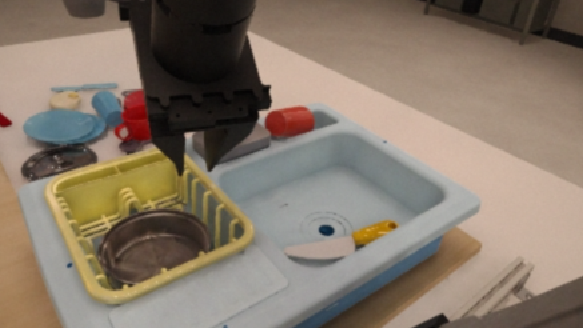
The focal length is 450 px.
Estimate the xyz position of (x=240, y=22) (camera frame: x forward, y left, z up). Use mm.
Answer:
(243, 28, 77)

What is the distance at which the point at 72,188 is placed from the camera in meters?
0.429

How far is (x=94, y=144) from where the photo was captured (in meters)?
0.685

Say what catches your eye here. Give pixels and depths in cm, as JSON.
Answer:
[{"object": "red cup", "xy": [280, 120], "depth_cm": 52.9}, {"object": "blue utensil", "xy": [107, 86], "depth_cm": 84.7}, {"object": "yellow dish rack", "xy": [99, 194], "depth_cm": 44.9}, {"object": "blue plate", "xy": [58, 126], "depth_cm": 70.5}]

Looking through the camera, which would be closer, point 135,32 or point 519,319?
point 519,319

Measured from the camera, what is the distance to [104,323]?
316mm

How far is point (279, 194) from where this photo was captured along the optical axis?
0.549 m

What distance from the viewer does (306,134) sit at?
1.834ft

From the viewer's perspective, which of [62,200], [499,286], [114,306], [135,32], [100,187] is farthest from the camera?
[499,286]

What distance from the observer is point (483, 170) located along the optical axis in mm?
704

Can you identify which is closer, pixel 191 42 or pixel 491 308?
pixel 191 42

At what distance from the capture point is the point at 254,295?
0.344 m

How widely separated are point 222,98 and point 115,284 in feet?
0.701

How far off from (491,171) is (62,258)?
23.84 inches

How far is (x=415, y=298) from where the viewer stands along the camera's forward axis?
47.3 centimetres

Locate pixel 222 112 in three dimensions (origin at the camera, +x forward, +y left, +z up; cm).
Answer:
(28.5, 4.4, 3.3)

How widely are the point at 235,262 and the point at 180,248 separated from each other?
0.105m

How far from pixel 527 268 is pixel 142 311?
16.15 inches
